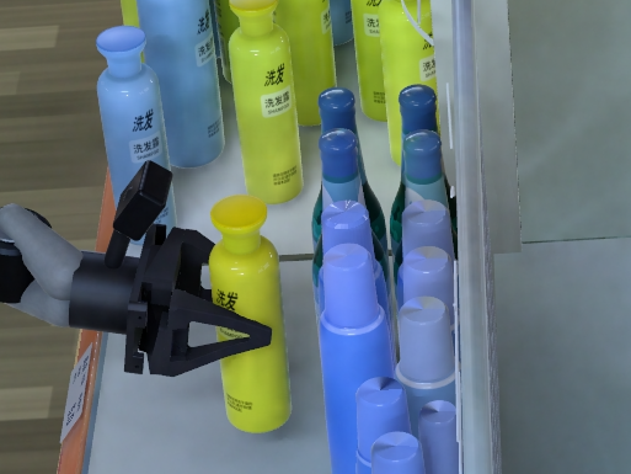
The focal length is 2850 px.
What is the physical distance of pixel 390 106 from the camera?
2.40m

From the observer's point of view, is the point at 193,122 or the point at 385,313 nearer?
the point at 385,313

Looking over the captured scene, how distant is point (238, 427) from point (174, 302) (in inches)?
5.56

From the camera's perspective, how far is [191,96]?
2.41 metres

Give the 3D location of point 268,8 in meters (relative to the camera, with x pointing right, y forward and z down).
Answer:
(-0.038, 2.297, -0.185)

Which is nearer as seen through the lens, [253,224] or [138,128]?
[253,224]

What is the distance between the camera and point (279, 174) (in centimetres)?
238.0

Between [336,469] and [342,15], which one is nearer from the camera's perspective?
[336,469]

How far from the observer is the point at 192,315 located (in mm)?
2014

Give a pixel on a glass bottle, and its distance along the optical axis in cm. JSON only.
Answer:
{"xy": [340, 184], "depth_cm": 205.0}

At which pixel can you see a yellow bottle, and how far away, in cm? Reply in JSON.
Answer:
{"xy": [250, 281], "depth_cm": 201.3}

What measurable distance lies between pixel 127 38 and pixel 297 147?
0.631ft

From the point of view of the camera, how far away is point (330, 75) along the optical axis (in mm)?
2474

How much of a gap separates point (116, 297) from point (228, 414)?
5.42 inches

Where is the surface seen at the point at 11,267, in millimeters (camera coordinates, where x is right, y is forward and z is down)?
(-220, 2060, 22)

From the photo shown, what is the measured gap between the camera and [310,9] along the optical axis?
2.42 m

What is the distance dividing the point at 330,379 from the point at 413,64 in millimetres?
446

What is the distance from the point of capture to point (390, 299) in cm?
212.1

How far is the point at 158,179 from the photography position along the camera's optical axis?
200.1cm
